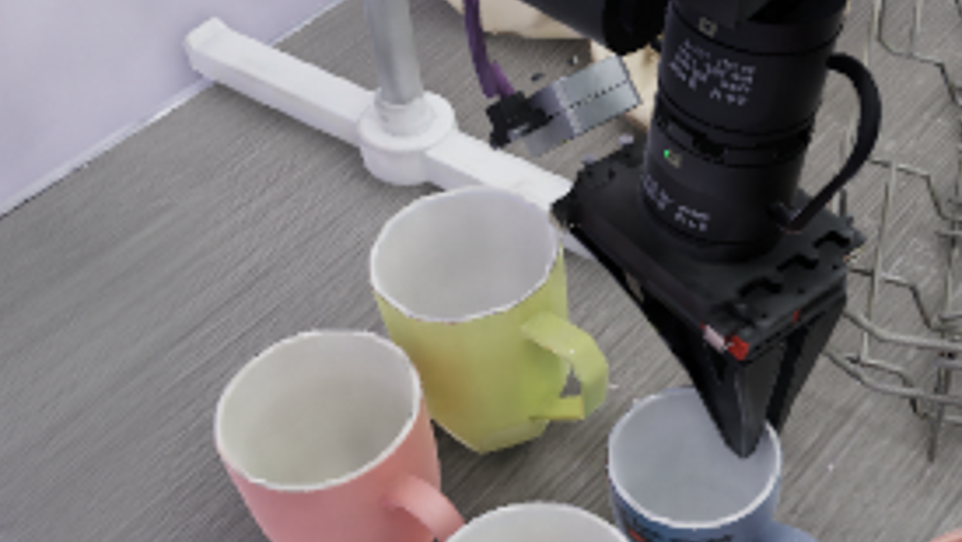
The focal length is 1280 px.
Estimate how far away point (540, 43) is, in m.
0.848
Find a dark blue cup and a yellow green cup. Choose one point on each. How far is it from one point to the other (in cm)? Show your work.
Dark blue cup: at (694, 529), depth: about 48.5 cm
Yellow green cup: at (494, 358), depth: about 55.3 cm
Difference across the image: about 10.4 cm
Depth difference = 55.3 - 48.5 = 6.8 cm
Straight-line distance = sqrt(difference across the image^2 + depth difference^2) = sqrt(10.4^2 + 6.8^2) = 12.4 cm
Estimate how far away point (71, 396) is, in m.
0.659
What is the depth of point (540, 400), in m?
0.594
